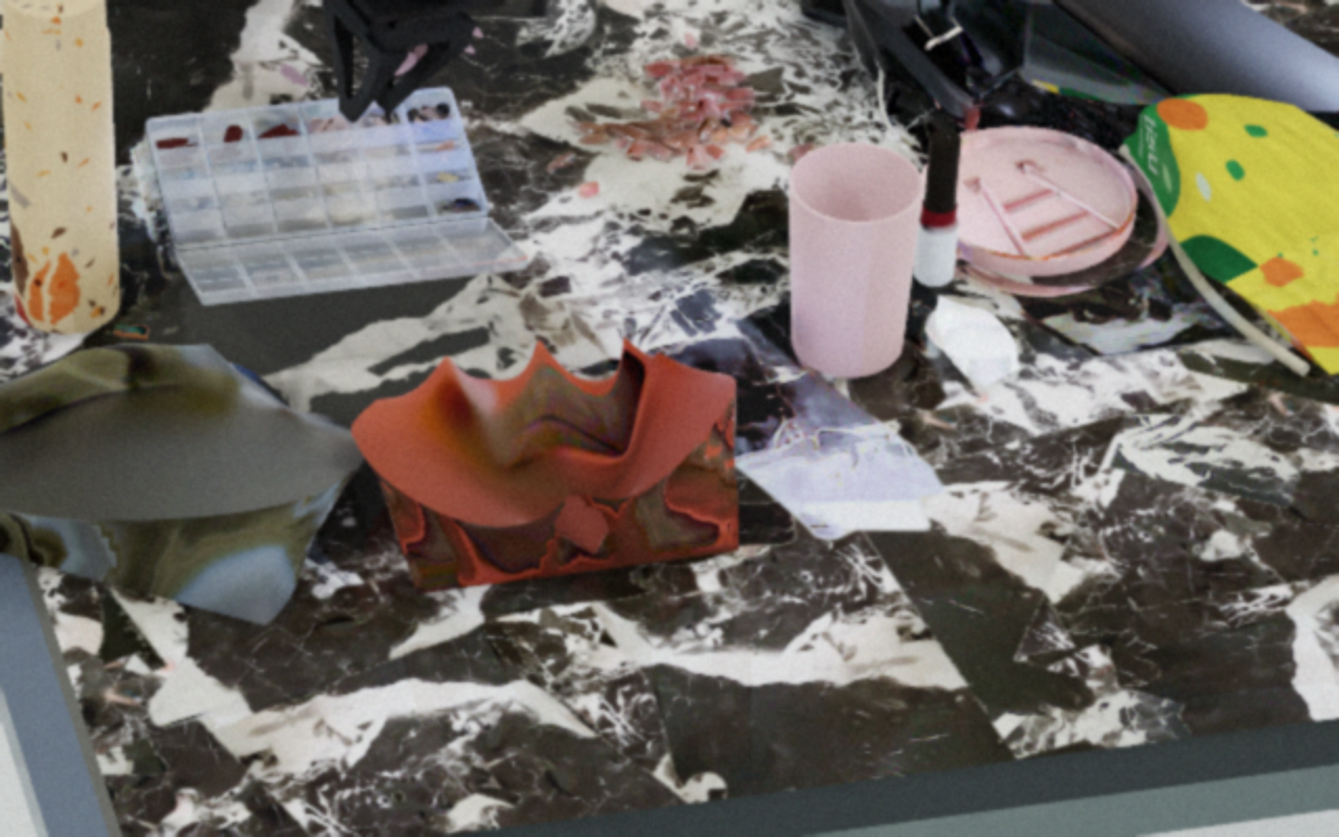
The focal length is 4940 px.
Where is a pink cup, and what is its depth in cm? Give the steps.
Location: (850, 289)
Opposite edges: (855, 142), (855, 376)
Span in the image = 376 - 142 = 234 px
True span ≈ 14.2 cm
Depth = focal length × true span / span in the image = 4940 × 14.2 / 234 = 299.8 cm
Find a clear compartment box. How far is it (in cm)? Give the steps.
Location: (360, 197)
Opposite edges: (163, 213), (478, 178)
Span in the image = √((478 - 163)² + (213 - 178)²) = 317 px
True span ≈ 20.2 cm
Depth = focal length × true span / span in the image = 4940 × 20.2 / 317 = 314.8 cm
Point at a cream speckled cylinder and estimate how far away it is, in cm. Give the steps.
Location: (74, 181)
Opposite edges: (6, 168), (115, 164)
Span in the image = √((115 - 6)² + (168 - 164)²) = 109 px
True span ≈ 6.5 cm
Depth = focal length × true span / span in the image = 4940 × 6.5 / 109 = 294.6 cm
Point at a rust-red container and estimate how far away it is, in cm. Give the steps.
Location: (471, 440)
Opposite edges: (378, 481), (734, 433)
Span in the image = √((734 - 378)² + (481 - 433)²) = 359 px
True span ≈ 21.2 cm
Depth = focal length × true span / span in the image = 4940 × 21.2 / 359 = 291.7 cm
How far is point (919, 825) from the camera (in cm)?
272.1
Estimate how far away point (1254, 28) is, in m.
3.183
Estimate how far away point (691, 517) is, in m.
2.873
